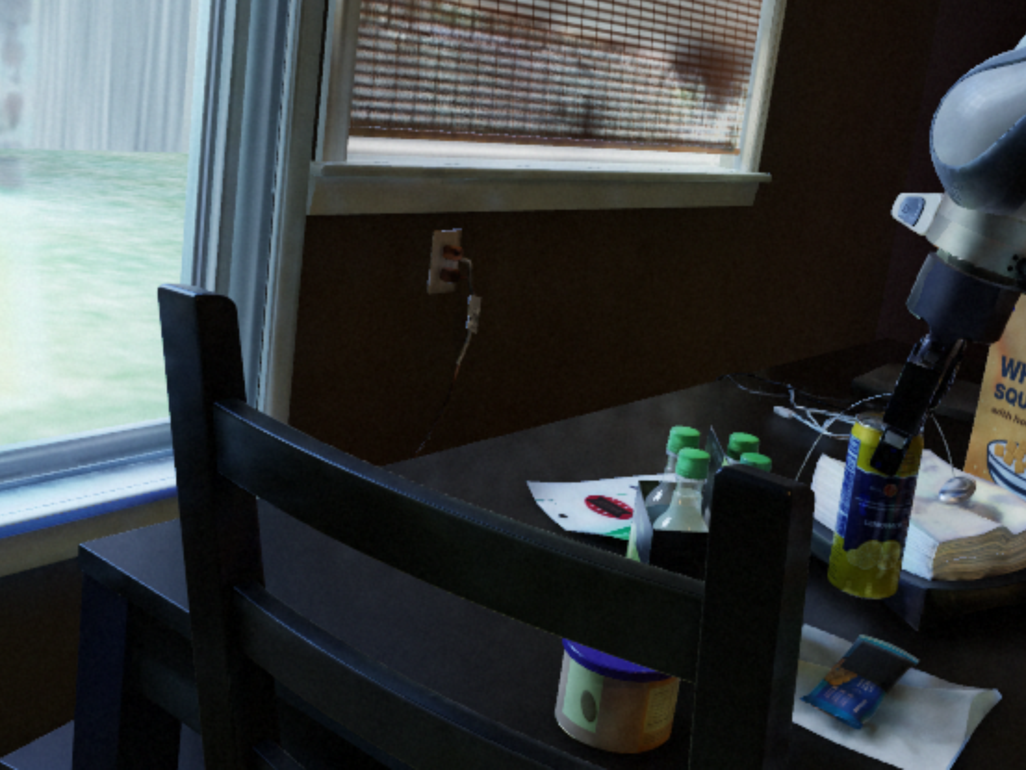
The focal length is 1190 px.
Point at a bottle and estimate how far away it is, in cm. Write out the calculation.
Pixel: (687, 513)
Opposite edges: (680, 530), (683, 476)
Apparent size = sqrt((683 - 680)**2 + (530 - 476)**2) = 54 px
Physical size ~ 4.3 cm
Depth = focal length * physical size / apparent size = 1190 * 4.3 / 54 = 94.8 cm
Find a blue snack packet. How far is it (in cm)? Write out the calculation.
Pixel: (848, 693)
Opposite edges: (838, 660), (883, 701)
Apparent size = sqrt((883 - 838)**2 + (701 - 660)**2) = 61 px
Physical size ~ 4.9 cm
Depth = focal length * physical size / apparent size = 1190 * 4.9 / 61 = 95.6 cm
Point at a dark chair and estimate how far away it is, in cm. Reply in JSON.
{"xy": [750, 726], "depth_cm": 52.0}
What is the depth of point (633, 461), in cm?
141.1
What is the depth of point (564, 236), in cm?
237.3
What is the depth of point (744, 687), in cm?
51.6
